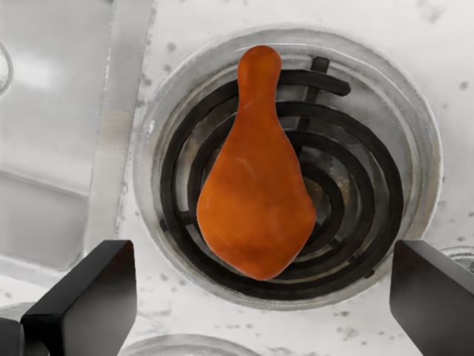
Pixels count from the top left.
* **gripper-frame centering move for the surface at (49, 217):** Left by 12.7 cm and down by 2.5 cm.
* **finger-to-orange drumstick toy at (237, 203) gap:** 2.0 cm.
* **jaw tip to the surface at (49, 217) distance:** 17.0 cm.
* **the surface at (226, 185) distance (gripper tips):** 2.6 cm.
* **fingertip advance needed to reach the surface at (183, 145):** 4.0 cm.
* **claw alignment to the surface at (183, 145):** Left by 2.8 cm and up by 2.8 cm.
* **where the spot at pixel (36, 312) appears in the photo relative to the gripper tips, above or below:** Below.
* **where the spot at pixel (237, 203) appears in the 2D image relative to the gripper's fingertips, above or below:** Above.
